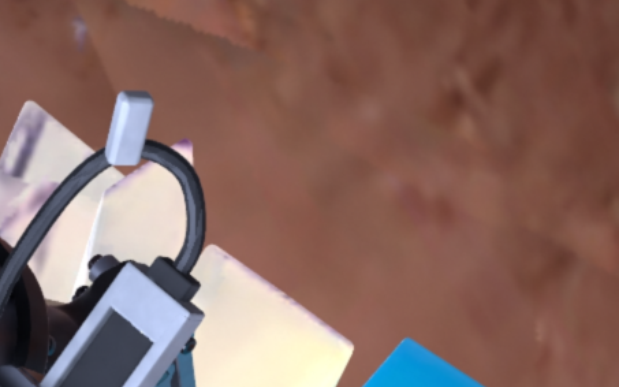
Input: Using depth, how far is point [305, 328] from point [176, 297]? I need it in inches. Roughly is fine. Tell me briefly.
Output: Point [305, 328] and point [176, 297] sit about 14 inches from each other.
Input: Depth of point [28, 118] minus depth of point [176, 297]? I need it in inches. Roughly is fine. Tell me briefly.
Output: Point [28, 118] is farther from the camera than point [176, 297] by 17 inches.
Input: From this vantage point, how far off is point [15, 220]? I need it in inches. Roughly is fine. Tell me briefly.
Output: In this image, the depth of point [15, 220] is roughly 34 inches.
Input: distance camera point [305, 328]
I need it in inches. Roughly is fine. Tell me briefly.
Output: Point [305, 328] sits 32 inches from the camera.
Input: Point [84, 337] or point [12, 170]: which one is farther away from the camera? Tell me briefly.
Output: Checking point [84, 337] against point [12, 170], the farther from the camera turns out to be point [12, 170].
Input: What's the length of the vector from point [84, 337] to point [28, 118]? I need it in inches. Roughly is fine. Tell me briefly.
Output: Taking depth into account, point [84, 337] and point [28, 118] are 18 inches apart.
Input: i need the depth for point [224, 272]
I need it in inches. Roughly is fine. Tell me briefly.
Output: Point [224, 272] has a depth from the camera of 32 inches.
